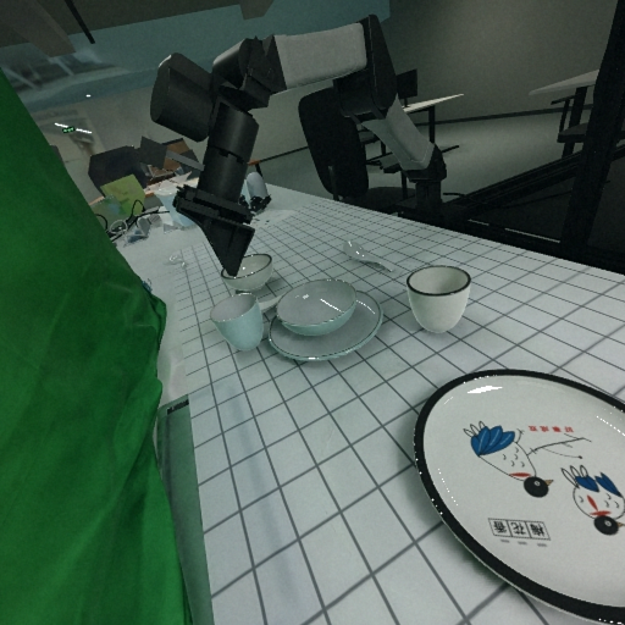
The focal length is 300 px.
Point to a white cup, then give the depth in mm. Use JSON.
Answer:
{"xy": [430, 297], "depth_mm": 358}

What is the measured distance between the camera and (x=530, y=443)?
0.26m

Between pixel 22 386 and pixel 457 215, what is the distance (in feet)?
2.63

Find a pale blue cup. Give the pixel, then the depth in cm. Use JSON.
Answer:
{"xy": [241, 331], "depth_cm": 43.0}

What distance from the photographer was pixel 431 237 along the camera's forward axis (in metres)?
0.66

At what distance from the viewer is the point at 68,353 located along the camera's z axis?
31.6 centimetres

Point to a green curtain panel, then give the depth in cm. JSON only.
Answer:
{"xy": [116, 338], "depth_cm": 41.9}

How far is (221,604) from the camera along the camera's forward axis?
222mm

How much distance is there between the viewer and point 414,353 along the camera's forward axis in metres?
0.39

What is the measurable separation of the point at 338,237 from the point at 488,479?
644 mm

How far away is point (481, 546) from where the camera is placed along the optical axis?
200 mm

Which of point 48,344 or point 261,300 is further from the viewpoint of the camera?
point 261,300

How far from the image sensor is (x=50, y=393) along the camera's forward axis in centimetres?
23.3

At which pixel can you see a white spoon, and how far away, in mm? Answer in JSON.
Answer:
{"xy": [359, 255], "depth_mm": 654}

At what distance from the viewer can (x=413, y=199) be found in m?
0.86

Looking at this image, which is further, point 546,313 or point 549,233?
point 549,233

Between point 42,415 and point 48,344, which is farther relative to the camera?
point 48,344

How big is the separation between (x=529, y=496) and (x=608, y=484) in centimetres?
5.8

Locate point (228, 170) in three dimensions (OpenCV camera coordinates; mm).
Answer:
(-107, -182, 382)

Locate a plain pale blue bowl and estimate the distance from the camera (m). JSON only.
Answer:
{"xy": [304, 311], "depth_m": 0.493}

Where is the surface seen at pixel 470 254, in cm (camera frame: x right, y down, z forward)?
(29.8, -10.9, 56.2)

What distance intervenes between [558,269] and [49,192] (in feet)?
2.48
